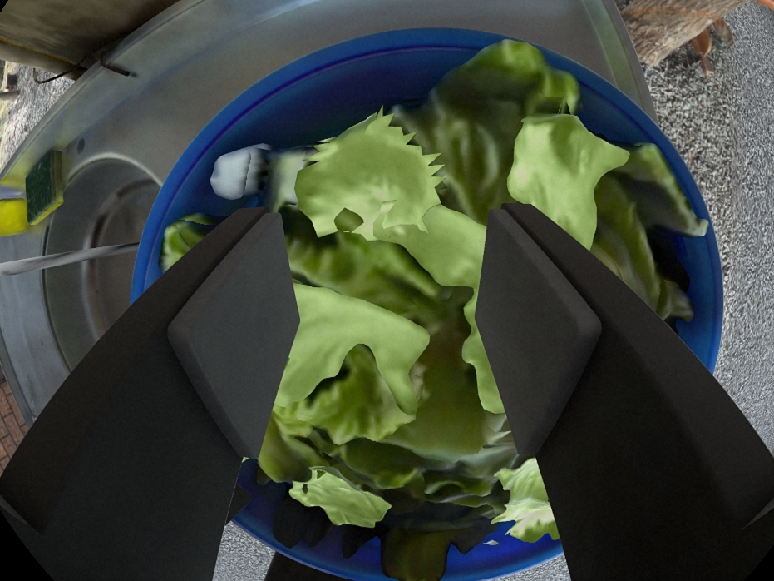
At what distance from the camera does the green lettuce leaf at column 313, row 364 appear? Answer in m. 0.106 metres
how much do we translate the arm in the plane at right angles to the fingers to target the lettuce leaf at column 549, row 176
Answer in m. right 0.057 metres / up 0.011 metres
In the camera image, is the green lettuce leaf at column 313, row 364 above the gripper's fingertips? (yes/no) no
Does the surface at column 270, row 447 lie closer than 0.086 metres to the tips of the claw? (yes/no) no
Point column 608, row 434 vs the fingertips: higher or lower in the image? lower
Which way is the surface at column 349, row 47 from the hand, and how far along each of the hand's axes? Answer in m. left 0.013 metres / up 0.054 metres / forward 0.063 metres
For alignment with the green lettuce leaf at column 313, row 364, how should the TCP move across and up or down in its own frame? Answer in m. left 0.027 metres / down 0.049 metres
